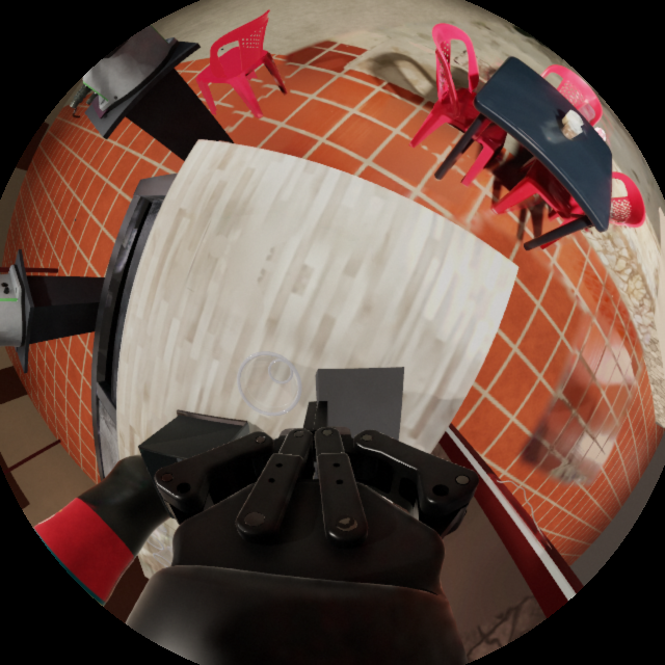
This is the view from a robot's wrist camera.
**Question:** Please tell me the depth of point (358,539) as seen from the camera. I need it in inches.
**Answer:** The camera is 1.9 in from point (358,539).

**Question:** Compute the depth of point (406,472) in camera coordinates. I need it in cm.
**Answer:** The depth is 8.3 cm.

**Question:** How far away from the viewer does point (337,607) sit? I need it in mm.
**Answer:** I'd say 19 mm.

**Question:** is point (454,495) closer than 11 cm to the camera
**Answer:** yes

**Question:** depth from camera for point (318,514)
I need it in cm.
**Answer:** It's about 6.3 cm away.

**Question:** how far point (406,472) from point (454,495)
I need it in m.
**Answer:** Roughly 0.024 m in a straight line.

